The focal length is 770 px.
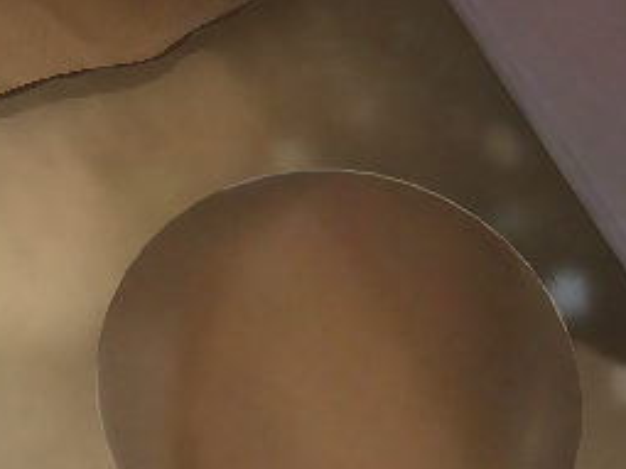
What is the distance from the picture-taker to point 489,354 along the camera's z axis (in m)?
0.066

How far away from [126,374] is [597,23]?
0.176 ft

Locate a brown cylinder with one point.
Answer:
(315,354)

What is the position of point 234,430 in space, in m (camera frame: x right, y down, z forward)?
(-0.007, 0.017, 0.065)

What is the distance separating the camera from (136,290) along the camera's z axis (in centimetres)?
6.9

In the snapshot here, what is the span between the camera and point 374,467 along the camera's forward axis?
0.211 feet

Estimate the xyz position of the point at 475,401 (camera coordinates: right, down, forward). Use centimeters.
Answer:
(1.4, 1.4, 6.5)

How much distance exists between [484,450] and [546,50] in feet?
0.120

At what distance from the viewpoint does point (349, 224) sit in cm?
6.9

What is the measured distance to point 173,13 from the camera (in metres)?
0.112

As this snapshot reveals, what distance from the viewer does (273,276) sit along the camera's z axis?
0.069 meters

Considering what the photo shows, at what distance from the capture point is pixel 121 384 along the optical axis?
0.067m

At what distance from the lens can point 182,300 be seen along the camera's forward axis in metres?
0.068
